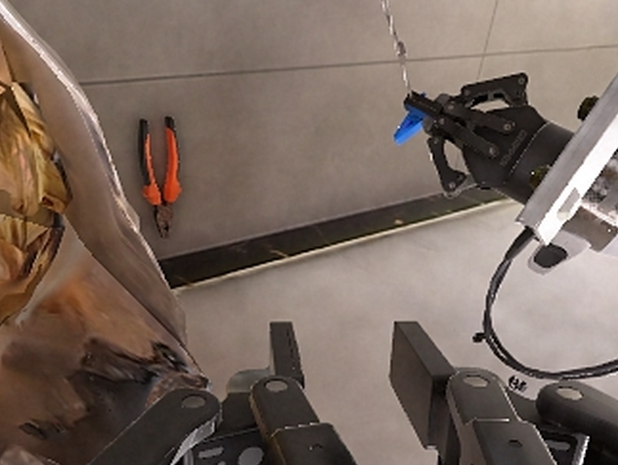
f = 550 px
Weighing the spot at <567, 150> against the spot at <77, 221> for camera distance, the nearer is the spot at <567, 150>.
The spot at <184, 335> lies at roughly 0.370 metres from the camera.
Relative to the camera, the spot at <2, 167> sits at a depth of 0.461 metres.
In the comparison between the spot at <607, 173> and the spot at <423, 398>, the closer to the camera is the spot at <423, 398>.
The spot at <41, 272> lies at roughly 0.521 metres from the camera.
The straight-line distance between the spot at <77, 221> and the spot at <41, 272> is 0.063 metres.
